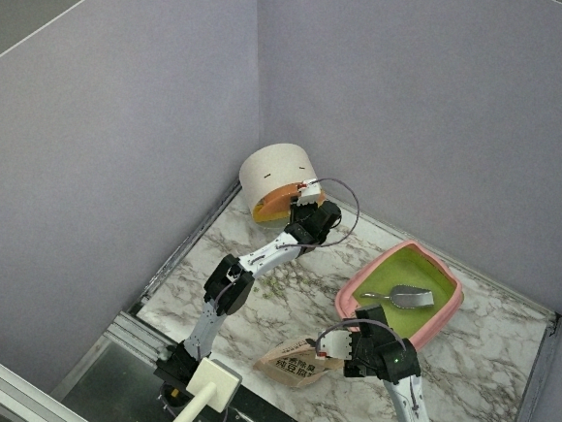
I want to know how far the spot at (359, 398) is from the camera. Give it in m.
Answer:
1.51
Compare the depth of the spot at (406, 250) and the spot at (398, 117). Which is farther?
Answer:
spot at (406, 250)
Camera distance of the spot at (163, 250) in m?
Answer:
1.70
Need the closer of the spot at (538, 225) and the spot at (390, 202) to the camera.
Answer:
spot at (538, 225)
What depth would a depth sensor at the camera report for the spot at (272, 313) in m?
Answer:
1.64
